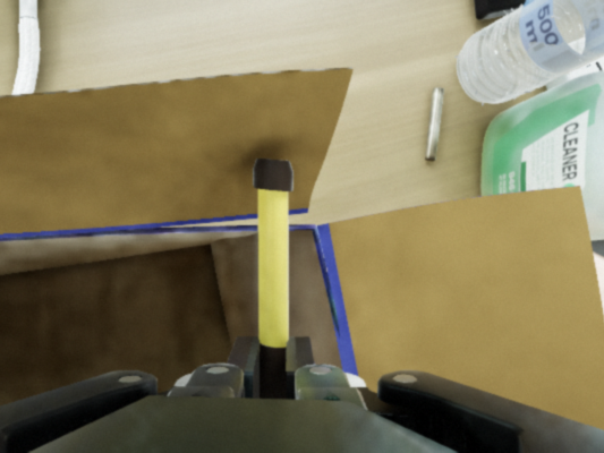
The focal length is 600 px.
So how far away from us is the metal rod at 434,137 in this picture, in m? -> 0.501m
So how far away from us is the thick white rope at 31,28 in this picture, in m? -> 0.395m
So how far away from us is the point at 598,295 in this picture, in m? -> 0.189m
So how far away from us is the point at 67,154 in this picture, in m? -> 0.154m
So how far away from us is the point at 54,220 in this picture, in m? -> 0.179m
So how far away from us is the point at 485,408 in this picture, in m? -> 0.114m
